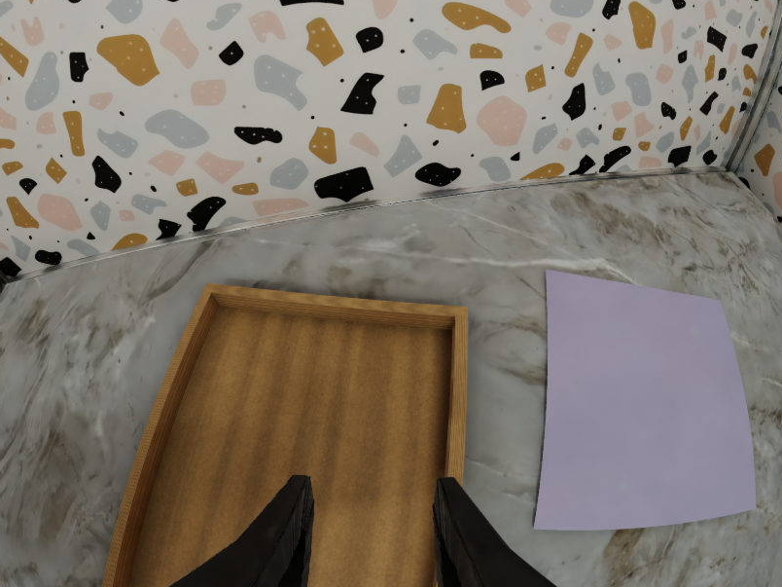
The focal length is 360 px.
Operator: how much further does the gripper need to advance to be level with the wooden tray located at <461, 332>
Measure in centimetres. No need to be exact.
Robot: The wooden tray located at <461, 332>: 13 cm.
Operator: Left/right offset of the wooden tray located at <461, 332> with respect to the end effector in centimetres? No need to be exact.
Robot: 5 cm to the right.
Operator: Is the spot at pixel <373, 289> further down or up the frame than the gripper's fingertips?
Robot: In the frame, the spot at pixel <373, 289> appears further up.
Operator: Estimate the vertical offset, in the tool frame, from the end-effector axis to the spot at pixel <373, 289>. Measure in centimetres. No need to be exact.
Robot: For the arm to point straight at the spot at pixel <373, 289>, its up/down shift in the gripper's own frame is 1 cm down.
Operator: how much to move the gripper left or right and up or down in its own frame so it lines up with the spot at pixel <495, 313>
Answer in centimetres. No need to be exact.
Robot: To line the gripper up with the spot at pixel <495, 313> in its own frame, it should move 8 cm to the right and 2 cm down.
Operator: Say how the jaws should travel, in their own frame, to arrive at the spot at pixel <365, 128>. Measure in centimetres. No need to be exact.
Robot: Shift 1 cm to the left, 11 cm up and 28 cm forward.
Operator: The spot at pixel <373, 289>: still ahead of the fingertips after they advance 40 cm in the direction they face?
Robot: No
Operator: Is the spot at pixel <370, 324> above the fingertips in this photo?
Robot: Yes.
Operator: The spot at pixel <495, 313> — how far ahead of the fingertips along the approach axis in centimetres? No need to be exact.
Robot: Approx. 17 cm.
